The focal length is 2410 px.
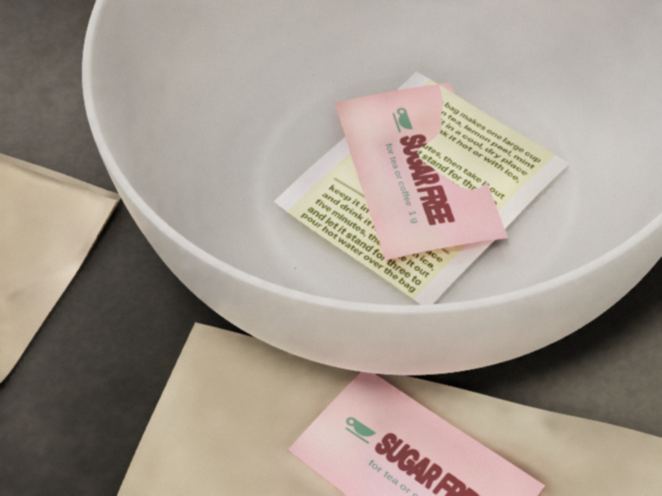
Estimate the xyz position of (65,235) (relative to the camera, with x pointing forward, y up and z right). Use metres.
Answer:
(0.671, 0.003, -0.074)

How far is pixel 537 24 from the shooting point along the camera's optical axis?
2.273 feet

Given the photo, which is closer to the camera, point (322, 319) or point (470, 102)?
point (322, 319)

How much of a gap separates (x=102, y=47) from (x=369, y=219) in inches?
3.45

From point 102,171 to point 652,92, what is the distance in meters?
0.157

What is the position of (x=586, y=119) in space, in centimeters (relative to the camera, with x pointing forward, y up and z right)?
(67.9, 3.6, 7.2)

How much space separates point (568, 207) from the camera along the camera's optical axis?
0.666 meters

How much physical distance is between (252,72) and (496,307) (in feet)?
0.478

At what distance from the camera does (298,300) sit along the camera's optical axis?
577mm

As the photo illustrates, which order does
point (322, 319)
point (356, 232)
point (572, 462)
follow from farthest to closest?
point (356, 232) → point (572, 462) → point (322, 319)

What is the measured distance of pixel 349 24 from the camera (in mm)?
700

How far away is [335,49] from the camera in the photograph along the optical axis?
2.292ft

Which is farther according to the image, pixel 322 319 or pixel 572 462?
pixel 572 462

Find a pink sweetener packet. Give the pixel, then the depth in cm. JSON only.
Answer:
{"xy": [381, 151], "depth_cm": 67.4}

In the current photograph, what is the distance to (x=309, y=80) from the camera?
0.695 metres

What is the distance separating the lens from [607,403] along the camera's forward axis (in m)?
0.634

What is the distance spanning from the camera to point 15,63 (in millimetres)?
714

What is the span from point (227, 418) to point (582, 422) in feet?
0.304
